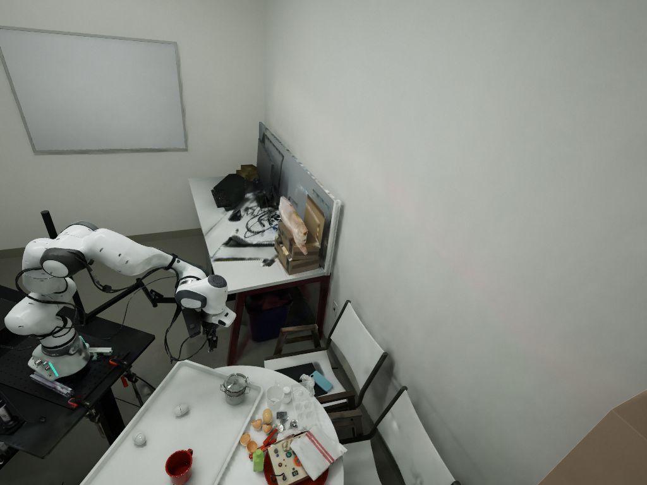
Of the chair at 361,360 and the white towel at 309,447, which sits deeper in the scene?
chair
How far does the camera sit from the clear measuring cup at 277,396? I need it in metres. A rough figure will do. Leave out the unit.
1.6
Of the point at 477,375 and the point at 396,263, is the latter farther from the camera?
yep
